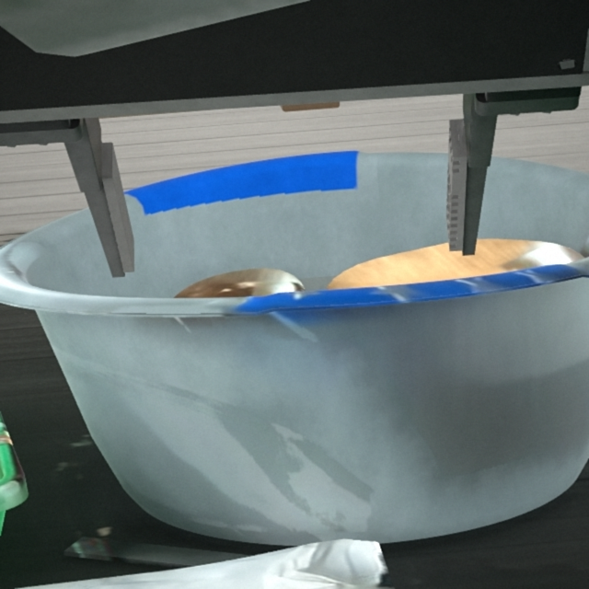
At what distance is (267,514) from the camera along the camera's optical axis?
3.648 ft

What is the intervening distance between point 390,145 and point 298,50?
6.031ft

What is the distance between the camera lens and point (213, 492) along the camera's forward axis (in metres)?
1.117

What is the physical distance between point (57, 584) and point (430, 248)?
33.9 cm

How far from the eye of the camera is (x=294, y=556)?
1.093m

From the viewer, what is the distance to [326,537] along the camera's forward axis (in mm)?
1115

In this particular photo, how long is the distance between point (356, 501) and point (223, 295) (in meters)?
0.221

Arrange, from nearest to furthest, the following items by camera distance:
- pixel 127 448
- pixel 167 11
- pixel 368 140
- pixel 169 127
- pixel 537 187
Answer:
pixel 167 11 → pixel 127 448 → pixel 537 187 → pixel 368 140 → pixel 169 127

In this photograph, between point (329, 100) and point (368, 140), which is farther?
point (368, 140)

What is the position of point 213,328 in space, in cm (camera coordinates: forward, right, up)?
(106.1, -3.9, -1.6)

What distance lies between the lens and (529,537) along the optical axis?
3.688ft

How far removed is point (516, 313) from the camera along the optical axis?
108.6cm

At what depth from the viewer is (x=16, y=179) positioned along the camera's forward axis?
2289mm

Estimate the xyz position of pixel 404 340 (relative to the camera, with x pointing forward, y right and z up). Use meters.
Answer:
(1.062, 0.053, -0.023)

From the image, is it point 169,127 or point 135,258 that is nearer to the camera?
point 135,258

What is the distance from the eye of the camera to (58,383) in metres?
1.480

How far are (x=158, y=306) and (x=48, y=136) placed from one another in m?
0.498
